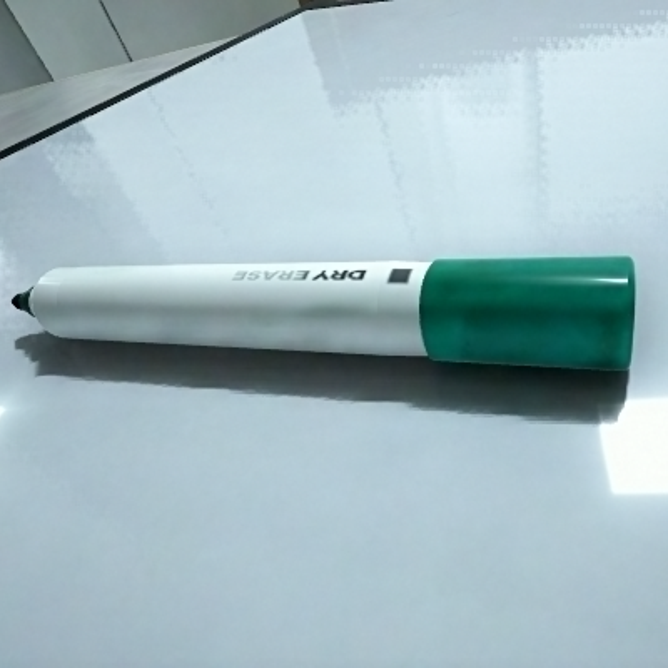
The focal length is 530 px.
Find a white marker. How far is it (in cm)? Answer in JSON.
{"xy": [366, 313], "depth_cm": 9.8}
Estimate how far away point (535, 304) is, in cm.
8.6
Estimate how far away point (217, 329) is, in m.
0.11
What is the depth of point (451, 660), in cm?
6.6
